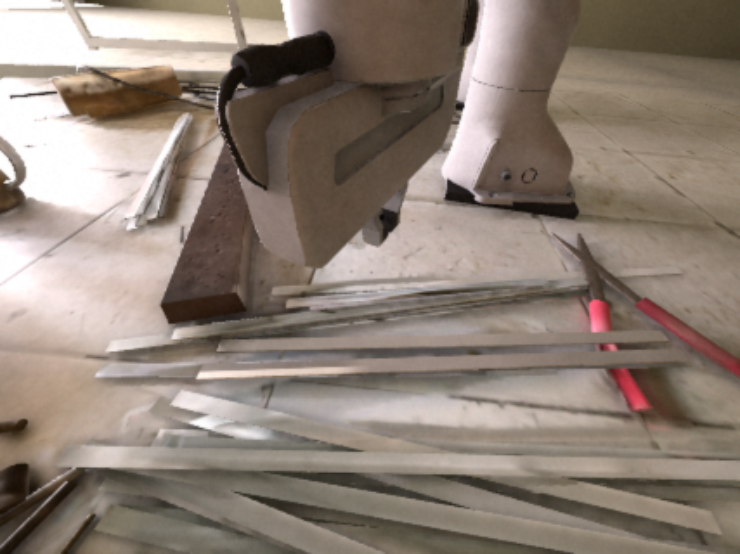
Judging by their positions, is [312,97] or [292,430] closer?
[312,97]

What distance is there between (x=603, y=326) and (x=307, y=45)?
0.32 metres

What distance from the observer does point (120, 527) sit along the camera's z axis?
17.0cm

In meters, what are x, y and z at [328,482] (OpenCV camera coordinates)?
(-0.026, 0.136, 0.181)

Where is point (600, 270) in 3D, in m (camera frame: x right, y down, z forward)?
(0.282, -0.008, 0.303)

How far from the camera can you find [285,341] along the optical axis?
250 mm

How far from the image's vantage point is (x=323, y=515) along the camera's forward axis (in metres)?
0.17

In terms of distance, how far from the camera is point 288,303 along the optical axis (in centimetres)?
26.8

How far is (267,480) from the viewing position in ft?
0.58

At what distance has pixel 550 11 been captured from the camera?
0.892 feet

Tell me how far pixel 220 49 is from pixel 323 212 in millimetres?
1558

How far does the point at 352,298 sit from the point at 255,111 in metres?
0.19

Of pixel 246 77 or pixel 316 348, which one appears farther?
pixel 316 348

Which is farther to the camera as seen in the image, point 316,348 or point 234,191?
point 234,191

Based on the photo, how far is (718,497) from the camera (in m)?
0.16

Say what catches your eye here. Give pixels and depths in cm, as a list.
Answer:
- dark brown beam (224, 260): 28.6 cm
- grey metal strip (439, 343): 24.0 cm

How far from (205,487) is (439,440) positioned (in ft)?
0.51

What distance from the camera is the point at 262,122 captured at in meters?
0.10
